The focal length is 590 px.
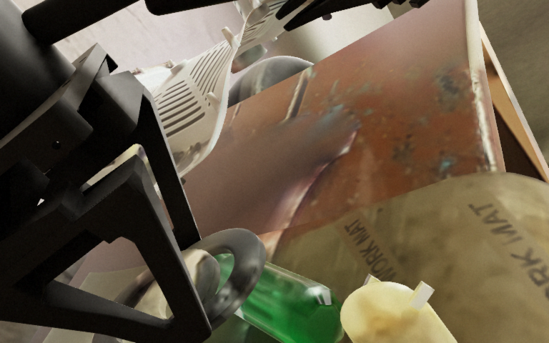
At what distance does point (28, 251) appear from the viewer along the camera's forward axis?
0.18 m

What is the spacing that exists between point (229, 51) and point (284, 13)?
6.5cm

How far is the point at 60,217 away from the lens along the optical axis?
17.4 cm

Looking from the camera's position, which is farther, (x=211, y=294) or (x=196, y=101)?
(x=196, y=101)

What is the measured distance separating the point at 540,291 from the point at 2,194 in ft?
0.68

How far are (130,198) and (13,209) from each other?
0.06 meters

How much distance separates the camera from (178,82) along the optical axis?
1.480 ft

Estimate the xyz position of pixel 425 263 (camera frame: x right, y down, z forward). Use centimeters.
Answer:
(7.1, 4.3, 28.0)

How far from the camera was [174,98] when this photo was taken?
1.430ft

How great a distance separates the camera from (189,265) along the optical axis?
26.2 centimetres

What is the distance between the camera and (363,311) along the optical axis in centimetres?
22.3

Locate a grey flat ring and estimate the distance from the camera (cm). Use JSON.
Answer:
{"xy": [216, 243], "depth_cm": 27.0}

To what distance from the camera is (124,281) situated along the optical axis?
444 millimetres

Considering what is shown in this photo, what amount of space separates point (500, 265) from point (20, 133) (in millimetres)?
195

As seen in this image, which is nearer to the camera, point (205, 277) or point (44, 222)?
point (44, 222)

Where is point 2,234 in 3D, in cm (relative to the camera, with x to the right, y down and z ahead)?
(-8.6, 2.0, 18.8)

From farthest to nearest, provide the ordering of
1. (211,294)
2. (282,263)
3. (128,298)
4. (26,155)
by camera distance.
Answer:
(282,263), (128,298), (211,294), (26,155)

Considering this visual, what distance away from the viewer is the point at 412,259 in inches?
11.33
